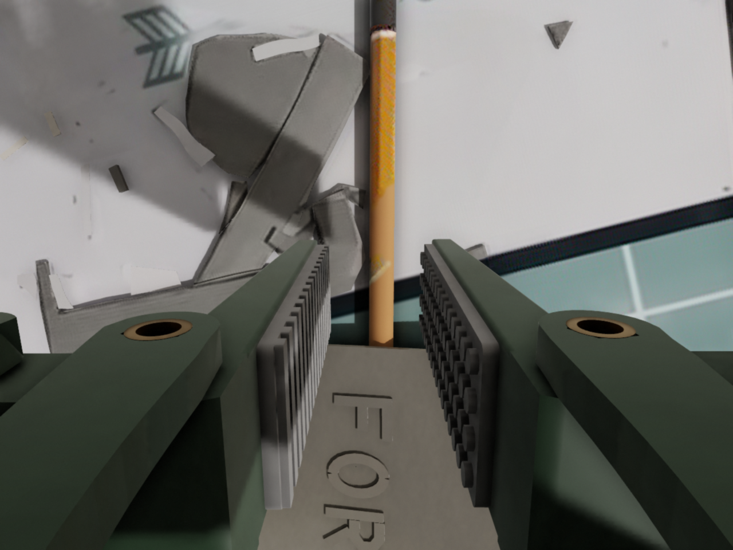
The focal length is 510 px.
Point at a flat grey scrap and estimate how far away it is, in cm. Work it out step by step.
Position in the image: (243, 139)
Endpoints: (232, 174), (260, 34)
Size in the image = sqrt((260 - 232)**2 + (174 - 34)**2) = 143 px
Physical size ~ 4.3 cm
Distance = focal length * physical size / size in the image = 510 * 4.3 / 143 = 15.3 cm
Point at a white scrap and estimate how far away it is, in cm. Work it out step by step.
Position in the image: (158, 277)
Endpoints: (131, 280), (179, 279)
Size in the image = sqrt((179 - 131)**2 + (280 - 279)**2) = 48 px
Physical size ~ 1.6 cm
Distance = focal length * physical size / size in the image = 510 * 1.6 / 48 = 17.0 cm
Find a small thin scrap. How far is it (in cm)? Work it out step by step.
Position in the image: (196, 153)
Endpoints: (156, 110), (208, 161)
Size in the image = sqrt((208 - 156)**2 + (161 - 110)**2) = 73 px
Physical size ~ 2.2 cm
Distance = focal length * physical size / size in the image = 510 * 2.2 / 73 = 15.4 cm
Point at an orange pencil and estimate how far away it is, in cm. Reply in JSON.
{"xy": [380, 286], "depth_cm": 15.8}
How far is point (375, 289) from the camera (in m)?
0.16
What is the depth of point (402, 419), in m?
0.16
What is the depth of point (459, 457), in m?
0.07
